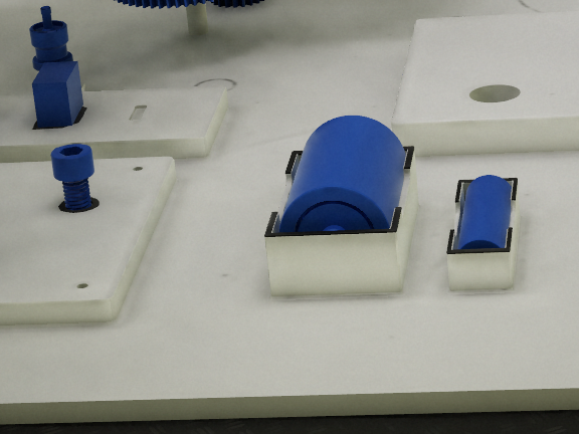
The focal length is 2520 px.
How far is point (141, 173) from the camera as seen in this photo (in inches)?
31.92

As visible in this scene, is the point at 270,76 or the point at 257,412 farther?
the point at 270,76

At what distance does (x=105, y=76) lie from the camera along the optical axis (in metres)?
0.927

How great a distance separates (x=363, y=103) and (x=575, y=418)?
0.780ft

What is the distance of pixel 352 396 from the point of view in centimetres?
67.2

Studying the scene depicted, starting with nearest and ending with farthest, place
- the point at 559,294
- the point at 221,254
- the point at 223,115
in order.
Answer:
the point at 559,294
the point at 221,254
the point at 223,115

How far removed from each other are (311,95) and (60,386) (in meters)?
0.226

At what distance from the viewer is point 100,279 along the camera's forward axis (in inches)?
28.97

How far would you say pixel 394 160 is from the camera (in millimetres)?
759

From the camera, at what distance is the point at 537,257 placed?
74.2 cm

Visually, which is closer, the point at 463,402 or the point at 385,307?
the point at 463,402

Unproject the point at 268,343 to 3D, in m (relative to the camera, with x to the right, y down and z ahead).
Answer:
(-0.006, 0.035, 0.706)

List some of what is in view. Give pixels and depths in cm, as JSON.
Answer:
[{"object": "blue stepped cylinder", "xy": [52, 46], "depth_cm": 89.8}, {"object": "blue screw", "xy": [77, 162], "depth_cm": 77.9}]

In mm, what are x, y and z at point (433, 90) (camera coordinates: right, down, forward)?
(48, -42, 842)

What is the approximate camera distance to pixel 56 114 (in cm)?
85.6

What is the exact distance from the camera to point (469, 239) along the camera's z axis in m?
0.724

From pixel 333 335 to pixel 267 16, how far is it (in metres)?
0.291

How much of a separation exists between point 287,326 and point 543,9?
0.278 metres
